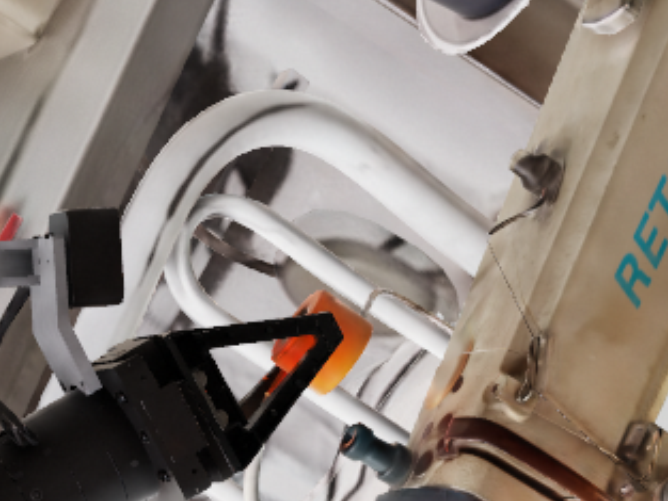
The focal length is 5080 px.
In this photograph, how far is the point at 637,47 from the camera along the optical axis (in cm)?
223.7

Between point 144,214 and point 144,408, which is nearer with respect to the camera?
point 144,408

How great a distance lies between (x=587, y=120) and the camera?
223.4cm

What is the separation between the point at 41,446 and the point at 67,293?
6.6 cm

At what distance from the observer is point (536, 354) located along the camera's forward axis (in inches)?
85.65

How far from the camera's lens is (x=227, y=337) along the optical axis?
217.3 centimetres

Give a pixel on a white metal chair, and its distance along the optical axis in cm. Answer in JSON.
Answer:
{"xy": [161, 216], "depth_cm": 287.8}

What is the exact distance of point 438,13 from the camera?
2.58 m

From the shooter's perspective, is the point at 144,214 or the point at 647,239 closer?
the point at 647,239

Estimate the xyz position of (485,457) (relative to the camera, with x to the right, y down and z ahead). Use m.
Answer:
(0.065, 0.088, 2.172)

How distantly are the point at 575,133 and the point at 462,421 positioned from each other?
6.12 inches

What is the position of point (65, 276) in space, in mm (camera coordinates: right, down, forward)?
(-114, 11, 2151)

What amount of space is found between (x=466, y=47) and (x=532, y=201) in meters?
0.30

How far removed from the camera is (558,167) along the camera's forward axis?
223.1 centimetres

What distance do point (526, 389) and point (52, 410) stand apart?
0.665 feet

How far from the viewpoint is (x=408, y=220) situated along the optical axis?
118.99 inches

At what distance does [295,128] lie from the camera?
2.94m
